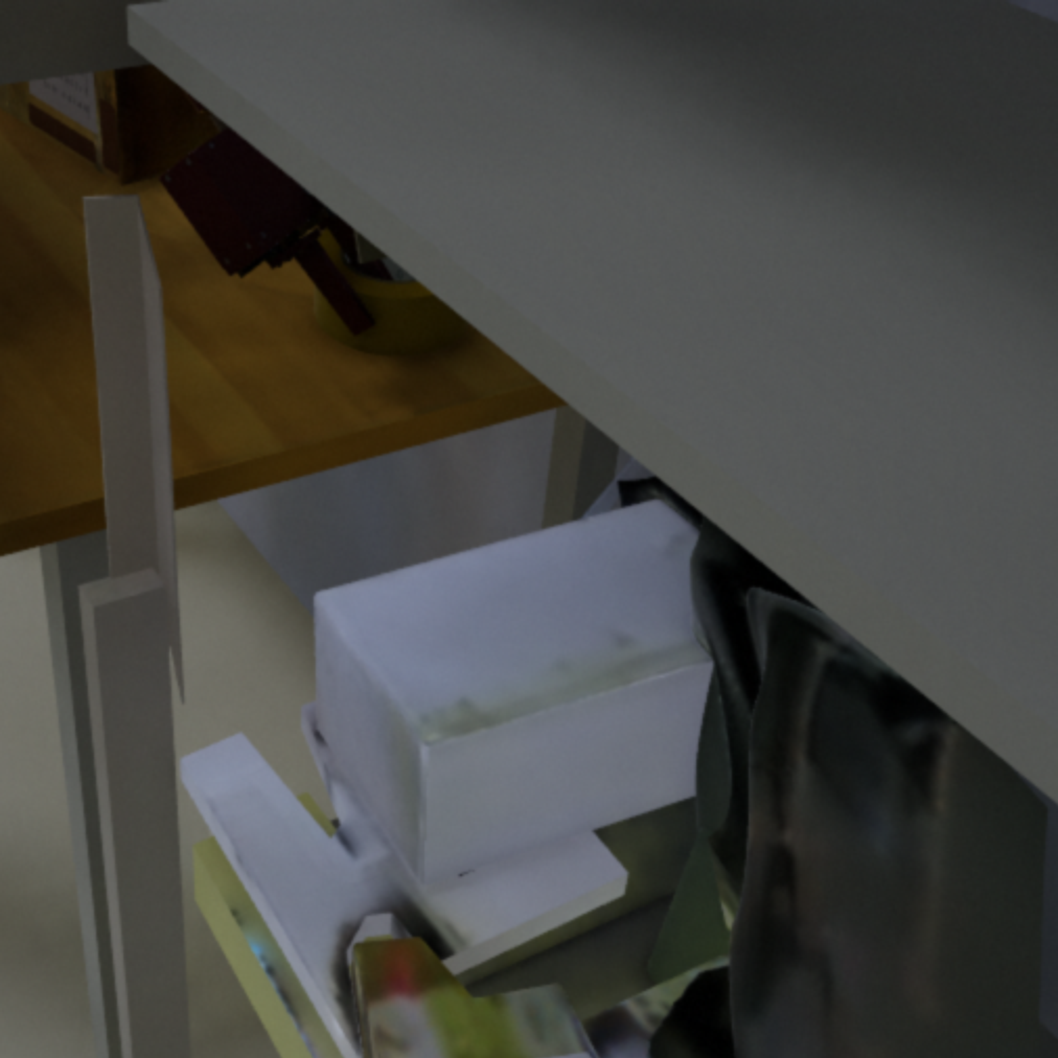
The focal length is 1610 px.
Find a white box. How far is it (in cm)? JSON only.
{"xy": [452, 764], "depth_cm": 97.4}
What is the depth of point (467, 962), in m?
1.018
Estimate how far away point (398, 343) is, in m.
1.198
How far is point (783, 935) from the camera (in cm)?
89.4
